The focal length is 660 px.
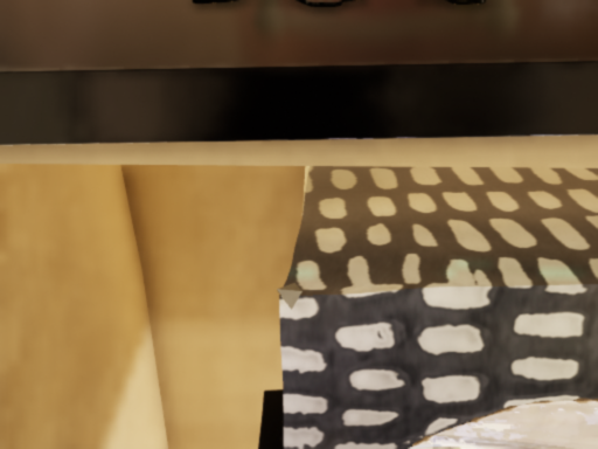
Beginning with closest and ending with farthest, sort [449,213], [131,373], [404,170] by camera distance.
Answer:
[449,213]
[404,170]
[131,373]

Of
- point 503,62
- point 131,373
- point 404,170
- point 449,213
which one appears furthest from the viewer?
point 131,373

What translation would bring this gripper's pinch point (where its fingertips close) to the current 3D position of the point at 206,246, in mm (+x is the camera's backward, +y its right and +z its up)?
(-113, -40, 39)

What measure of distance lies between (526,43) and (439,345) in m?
0.05

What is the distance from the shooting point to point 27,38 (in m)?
0.12

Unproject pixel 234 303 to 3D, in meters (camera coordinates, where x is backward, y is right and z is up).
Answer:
(-0.286, -0.028, -0.034)

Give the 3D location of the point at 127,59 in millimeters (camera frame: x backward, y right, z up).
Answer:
(-108, -28, 27)

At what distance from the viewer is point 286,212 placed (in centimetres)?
26.6

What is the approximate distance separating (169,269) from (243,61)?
0.605 feet

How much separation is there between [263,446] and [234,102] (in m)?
0.07

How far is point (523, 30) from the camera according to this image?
0.12m

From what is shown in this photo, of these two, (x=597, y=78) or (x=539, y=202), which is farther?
(x=539, y=202)

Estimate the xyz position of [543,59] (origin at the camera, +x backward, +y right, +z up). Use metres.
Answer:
(-0.103, 0.038, 0.026)

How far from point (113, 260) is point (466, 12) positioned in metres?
0.16

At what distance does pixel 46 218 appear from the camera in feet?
0.60

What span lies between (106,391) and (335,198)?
0.13m

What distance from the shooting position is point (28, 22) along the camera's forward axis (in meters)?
0.14

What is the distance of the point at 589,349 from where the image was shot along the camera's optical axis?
0.11 m

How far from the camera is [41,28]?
13.4 cm

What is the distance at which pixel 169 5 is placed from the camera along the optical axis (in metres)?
0.16

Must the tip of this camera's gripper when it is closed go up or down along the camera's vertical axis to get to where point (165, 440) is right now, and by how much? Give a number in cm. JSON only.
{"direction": "down", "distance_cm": 5.6}

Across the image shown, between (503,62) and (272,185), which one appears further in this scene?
(272,185)

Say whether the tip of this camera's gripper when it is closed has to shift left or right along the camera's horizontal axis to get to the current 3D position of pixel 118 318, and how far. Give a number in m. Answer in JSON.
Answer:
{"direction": "left", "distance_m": 0.069}

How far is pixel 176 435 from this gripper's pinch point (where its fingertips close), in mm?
181

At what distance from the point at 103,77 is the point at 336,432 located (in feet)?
0.24

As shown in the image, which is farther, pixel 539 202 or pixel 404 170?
pixel 404 170

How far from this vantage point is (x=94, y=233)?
0.22 m
